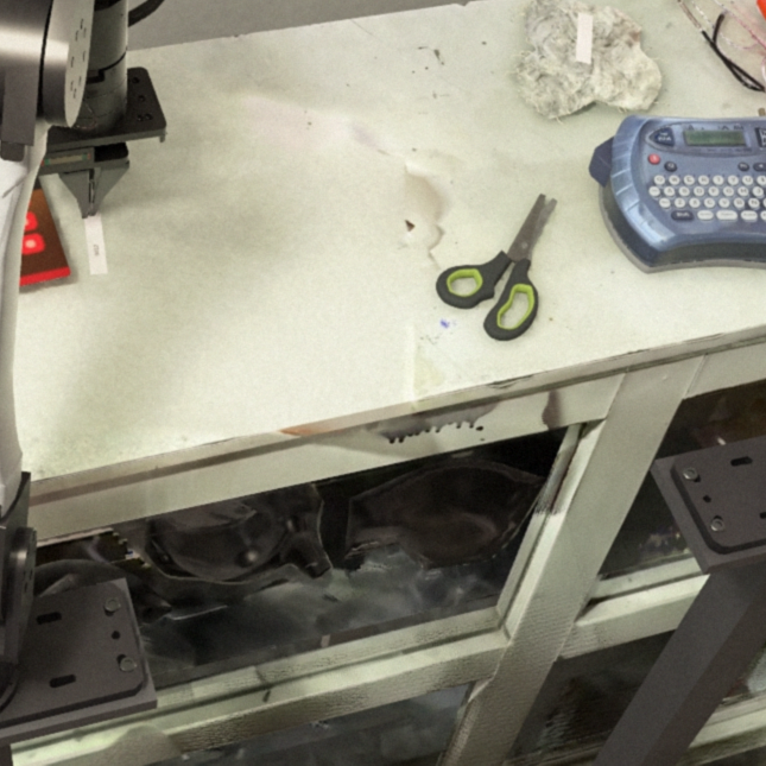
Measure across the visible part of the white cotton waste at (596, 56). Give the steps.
Actual size ≈ 10.6 cm
Endpoints: (520, 56), (647, 56)
Size in pixels = 647 − 520 = 127 px
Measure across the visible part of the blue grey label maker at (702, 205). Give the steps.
Actual size ≈ 11.3 cm
Endpoints: (702, 117), (703, 267)
Size in pixels = √((703 − 702)² + (267 − 117)²) = 150 px
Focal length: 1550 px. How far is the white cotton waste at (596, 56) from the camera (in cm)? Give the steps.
Distance from the camera = focal length × actual size ÷ size in pixels = 1550 × 10.6 ÷ 127 = 129.4 cm
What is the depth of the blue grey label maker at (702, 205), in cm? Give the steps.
Distance from the camera = focal length × actual size ÷ size in pixels = 1550 × 11.3 ÷ 150 = 116.8 cm
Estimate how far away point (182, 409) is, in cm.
103.0
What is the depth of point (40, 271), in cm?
107.0
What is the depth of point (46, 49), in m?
0.682
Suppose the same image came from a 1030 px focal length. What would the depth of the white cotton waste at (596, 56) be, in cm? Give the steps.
Distance from the camera = focal length × actual size ÷ size in pixels = 1030 × 10.6 ÷ 127 = 86.0 cm
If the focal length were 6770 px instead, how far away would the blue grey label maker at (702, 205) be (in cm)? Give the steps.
Distance from the camera = focal length × actual size ÷ size in pixels = 6770 × 11.3 ÷ 150 = 510.0 cm
